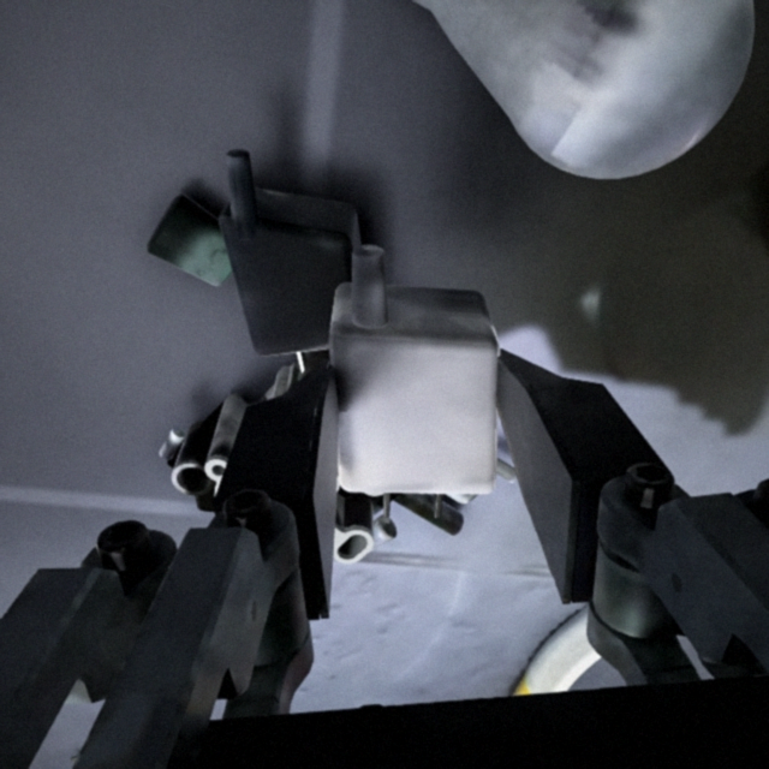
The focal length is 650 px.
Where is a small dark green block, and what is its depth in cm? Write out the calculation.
Pixel: (180, 243)
Opposite edges: (183, 270), (211, 215)
Size in pixels = √((211 - 183)² + (270 - 215)²) = 62 px
Real size ≈ 1.9 cm
Distance = focal length × real size / size in pixels = 650 × 1.9 / 62 = 19.9 cm
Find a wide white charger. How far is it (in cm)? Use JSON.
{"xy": [413, 352], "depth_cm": 12.5}
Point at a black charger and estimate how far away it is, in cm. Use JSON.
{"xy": [302, 269], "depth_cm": 18.4}
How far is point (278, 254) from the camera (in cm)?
18.1
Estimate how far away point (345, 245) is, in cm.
18.0
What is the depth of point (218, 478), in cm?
21.1
